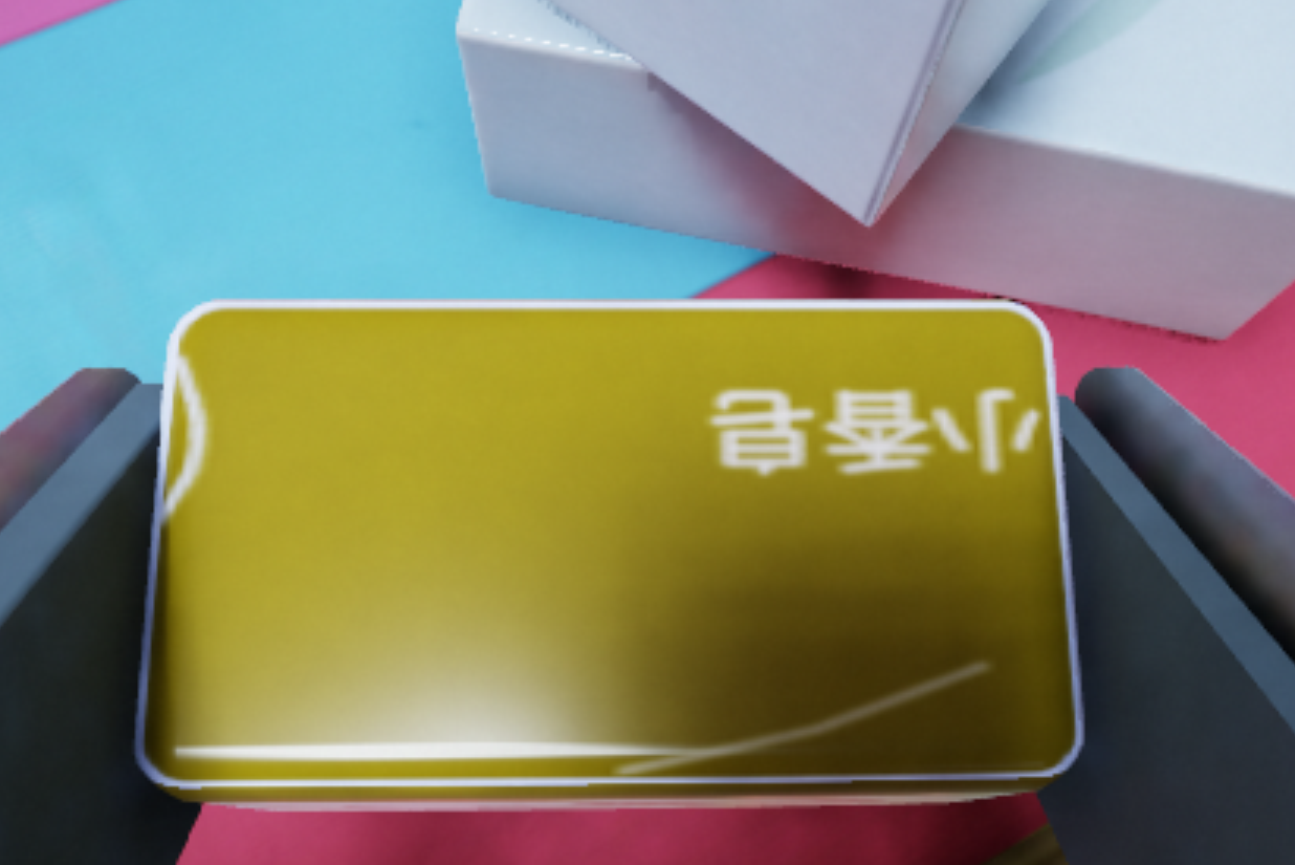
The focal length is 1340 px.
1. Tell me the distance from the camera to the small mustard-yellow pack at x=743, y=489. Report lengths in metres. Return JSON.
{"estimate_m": 0.067}
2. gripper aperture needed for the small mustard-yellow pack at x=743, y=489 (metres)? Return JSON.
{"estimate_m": 0.026}
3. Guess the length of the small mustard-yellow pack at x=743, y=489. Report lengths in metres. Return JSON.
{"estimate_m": 0.045}
